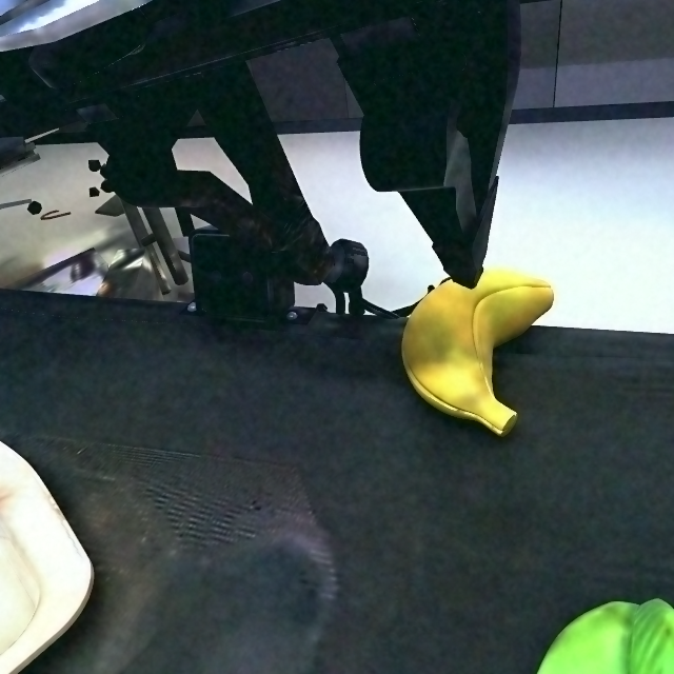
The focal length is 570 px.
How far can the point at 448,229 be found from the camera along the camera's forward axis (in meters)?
0.143

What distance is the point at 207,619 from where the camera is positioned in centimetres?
16.2

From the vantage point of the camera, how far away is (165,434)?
0.758 ft

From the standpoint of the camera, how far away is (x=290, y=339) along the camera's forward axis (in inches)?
10.85

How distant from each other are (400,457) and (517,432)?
44mm

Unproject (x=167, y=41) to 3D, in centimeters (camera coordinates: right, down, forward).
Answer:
(-3.5, -6.2, 11.9)

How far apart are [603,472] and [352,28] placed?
156mm

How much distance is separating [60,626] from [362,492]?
95 millimetres

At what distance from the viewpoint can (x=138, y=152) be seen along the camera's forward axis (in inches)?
6.14

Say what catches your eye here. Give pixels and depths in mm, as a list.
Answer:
- yellow banana (441, 367): 202 mm

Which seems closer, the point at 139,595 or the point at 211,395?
the point at 139,595

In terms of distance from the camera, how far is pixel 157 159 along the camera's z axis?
155 mm

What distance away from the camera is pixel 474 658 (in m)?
0.144

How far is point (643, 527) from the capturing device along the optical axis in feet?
0.552

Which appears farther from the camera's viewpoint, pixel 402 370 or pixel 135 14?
pixel 402 370

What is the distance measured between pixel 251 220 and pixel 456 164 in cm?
8.0

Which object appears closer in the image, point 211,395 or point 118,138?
point 118,138

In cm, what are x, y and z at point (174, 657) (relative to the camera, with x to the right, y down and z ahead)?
(-4.4, 8.7, 15.5)
